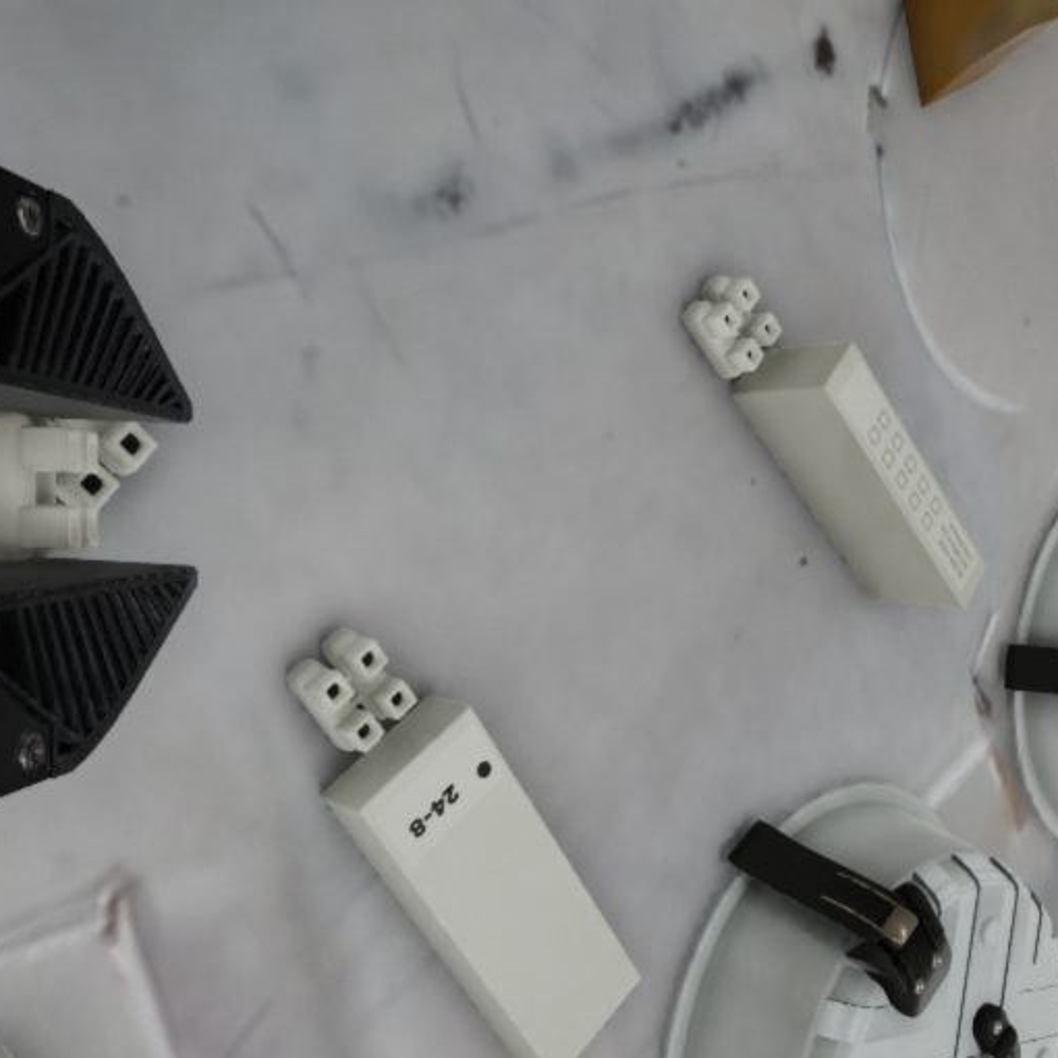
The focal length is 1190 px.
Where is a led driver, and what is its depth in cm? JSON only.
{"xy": [461, 791], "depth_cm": 27.0}
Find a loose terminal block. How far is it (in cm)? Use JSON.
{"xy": [735, 330], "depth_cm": 32.2}
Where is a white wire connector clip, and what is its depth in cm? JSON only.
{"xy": [23, 513], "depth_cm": 18.0}
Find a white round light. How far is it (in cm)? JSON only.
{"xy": [810, 982], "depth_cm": 33.4}
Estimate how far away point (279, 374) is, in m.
0.25
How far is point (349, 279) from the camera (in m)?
0.26
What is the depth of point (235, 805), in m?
0.25
